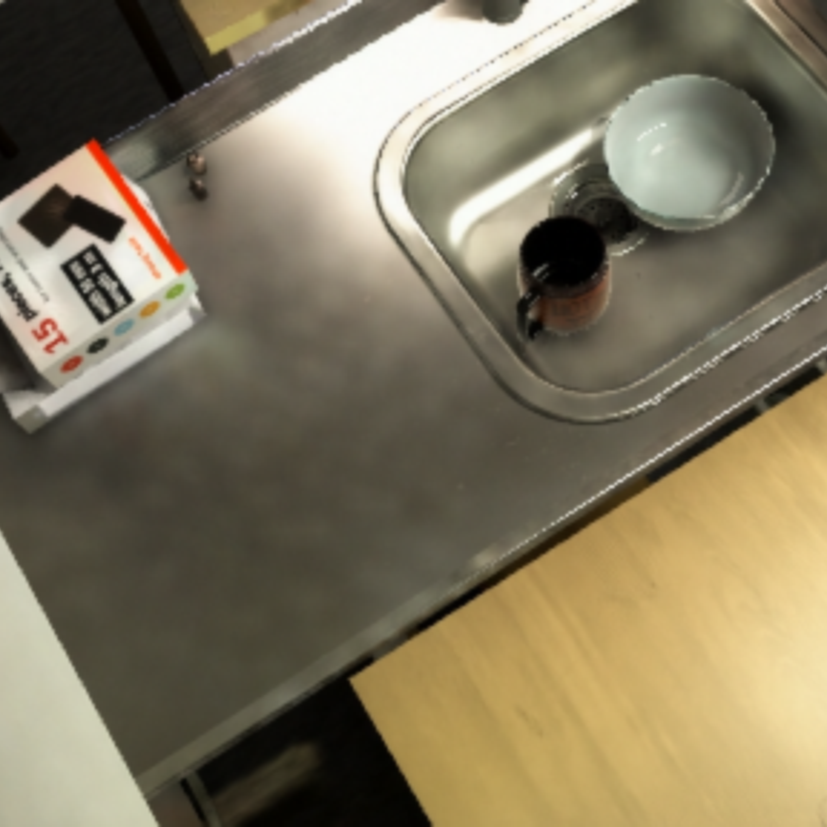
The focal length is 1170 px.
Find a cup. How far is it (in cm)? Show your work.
Location: (578, 274)
Edge pixels: (562, 216), (562, 335)
Size in the image = 335 - 216 = 119 px
Physical size ~ 12.3 cm
Depth = focal length * physical size / size in the image = 1170 * 12.3 / 119 = 120.9 cm
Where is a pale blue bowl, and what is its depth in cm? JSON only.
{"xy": [659, 173], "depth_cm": 129.1}
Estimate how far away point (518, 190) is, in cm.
130.9
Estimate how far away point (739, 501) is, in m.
1.01
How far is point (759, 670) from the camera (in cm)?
96.3
